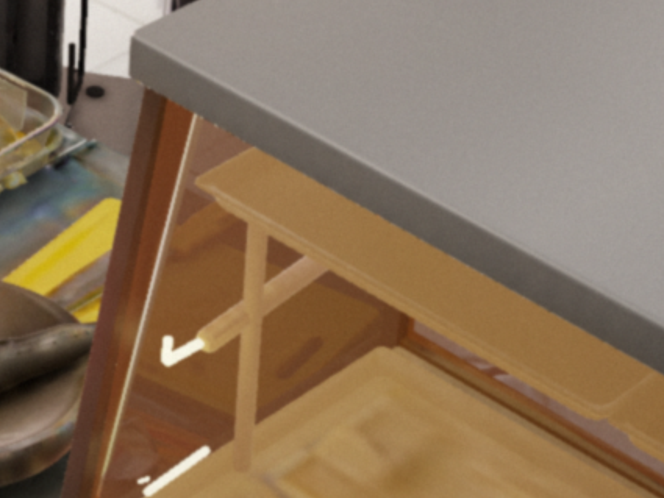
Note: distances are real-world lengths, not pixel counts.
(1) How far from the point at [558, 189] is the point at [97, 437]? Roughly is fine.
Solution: 0.5 m
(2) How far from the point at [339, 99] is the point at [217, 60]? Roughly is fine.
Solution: 0.1 m
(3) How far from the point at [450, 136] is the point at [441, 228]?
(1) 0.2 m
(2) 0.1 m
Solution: (2) 0.1 m
